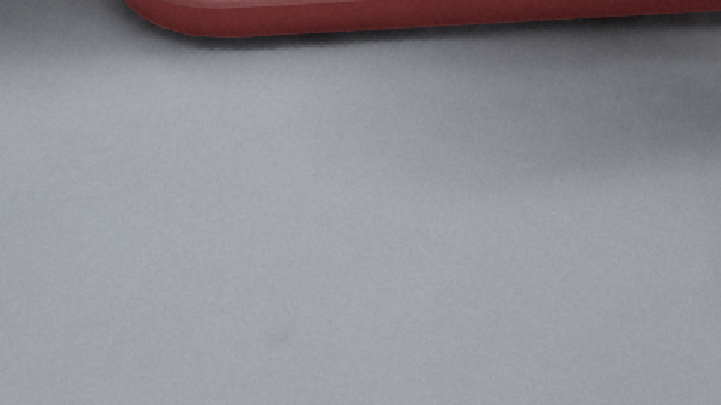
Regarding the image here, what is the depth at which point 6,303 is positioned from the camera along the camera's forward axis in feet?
0.46

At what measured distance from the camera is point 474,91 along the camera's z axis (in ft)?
0.61

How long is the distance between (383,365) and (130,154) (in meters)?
0.07

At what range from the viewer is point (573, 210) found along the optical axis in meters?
0.17

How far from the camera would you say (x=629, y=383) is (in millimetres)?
148

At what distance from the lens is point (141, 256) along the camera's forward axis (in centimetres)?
15.0

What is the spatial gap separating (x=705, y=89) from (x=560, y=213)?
56mm

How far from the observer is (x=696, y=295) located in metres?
0.16

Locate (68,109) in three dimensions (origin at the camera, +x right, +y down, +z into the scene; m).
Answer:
(-0.074, -0.023, 0.171)

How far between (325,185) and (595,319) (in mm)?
59

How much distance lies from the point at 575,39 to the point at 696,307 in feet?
0.25

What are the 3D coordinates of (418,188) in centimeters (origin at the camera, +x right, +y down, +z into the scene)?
(1.2, -0.4, 16.8)

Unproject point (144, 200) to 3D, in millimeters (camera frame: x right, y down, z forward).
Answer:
(-49, 0, 158)

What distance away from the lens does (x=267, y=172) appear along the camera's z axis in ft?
0.55

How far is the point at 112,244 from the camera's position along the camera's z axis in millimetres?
151

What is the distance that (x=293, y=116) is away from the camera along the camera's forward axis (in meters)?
0.18
